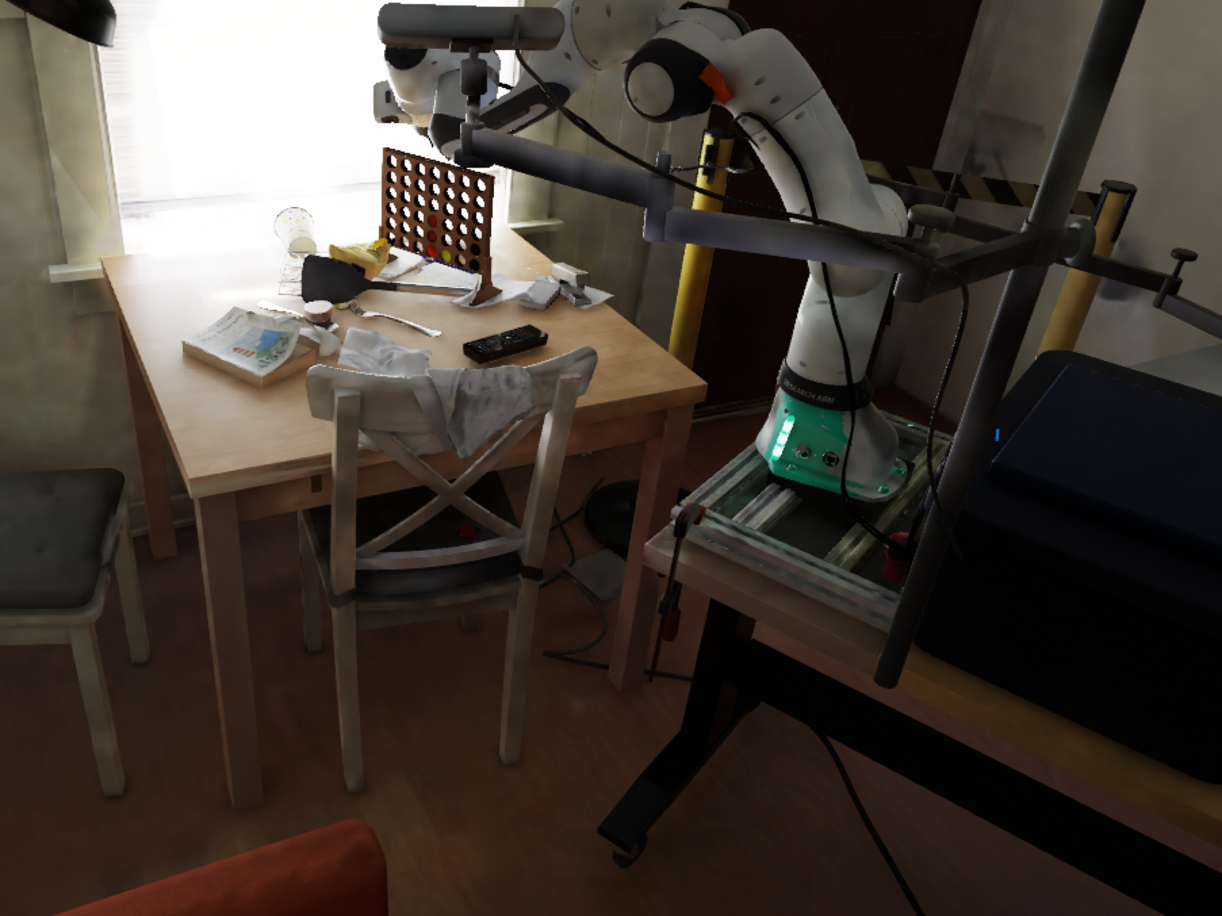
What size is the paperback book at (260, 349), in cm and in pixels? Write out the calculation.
Physical size: about 22.1 cm
Edges: (194, 334), (315, 362)
Size in pixels = sqrt((315 - 194)^2 + (362 - 334)^2) = 124 px
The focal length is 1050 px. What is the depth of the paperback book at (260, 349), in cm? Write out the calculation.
Depth = focal length * physical size / size in pixels = 1050 * 22.1 / 124 = 187.1 cm
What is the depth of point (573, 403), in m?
1.560
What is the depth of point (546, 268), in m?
2.256
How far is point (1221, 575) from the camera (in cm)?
110.1
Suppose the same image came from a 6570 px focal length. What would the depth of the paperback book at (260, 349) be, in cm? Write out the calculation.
Depth = focal length * physical size / size in pixels = 6570 * 22.1 / 124 = 1170.9 cm
